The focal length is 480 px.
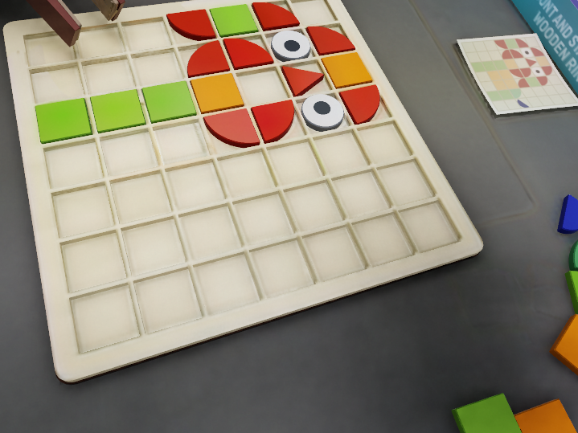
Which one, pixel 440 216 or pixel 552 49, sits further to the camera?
pixel 552 49

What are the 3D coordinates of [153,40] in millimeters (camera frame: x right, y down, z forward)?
(-86, -112, 305)

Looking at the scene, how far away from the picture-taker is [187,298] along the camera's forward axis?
0.228 metres

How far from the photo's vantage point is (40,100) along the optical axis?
10.73 inches

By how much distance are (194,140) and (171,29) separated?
3.58 inches

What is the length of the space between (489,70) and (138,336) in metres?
0.281

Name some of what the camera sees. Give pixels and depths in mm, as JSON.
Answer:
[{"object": "green square tile", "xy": [73, 112], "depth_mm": 265}, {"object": "wooden mosaic board", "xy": [294, 243], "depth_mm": 248}, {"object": "orange square tile", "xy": [572, 347], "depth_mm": 236}, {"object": "pattern card", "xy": [528, 72], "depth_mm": 333}, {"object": "red quarter tile", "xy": [236, 49], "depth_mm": 303}]

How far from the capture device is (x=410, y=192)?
0.272 m

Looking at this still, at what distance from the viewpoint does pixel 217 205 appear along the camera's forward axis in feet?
0.820

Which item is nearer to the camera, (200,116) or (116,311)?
(116,311)

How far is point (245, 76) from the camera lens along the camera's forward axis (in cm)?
29.9

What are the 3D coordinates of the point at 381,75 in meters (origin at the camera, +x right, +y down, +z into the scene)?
(0.060, -0.091, 0.309)

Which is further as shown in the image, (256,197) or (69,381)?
(256,197)

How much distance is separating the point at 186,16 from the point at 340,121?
0.125 metres

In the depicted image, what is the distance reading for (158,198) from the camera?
0.252 m

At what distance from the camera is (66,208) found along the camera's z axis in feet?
0.797

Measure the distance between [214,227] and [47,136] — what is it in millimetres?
103

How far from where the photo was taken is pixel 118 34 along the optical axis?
0.304 meters
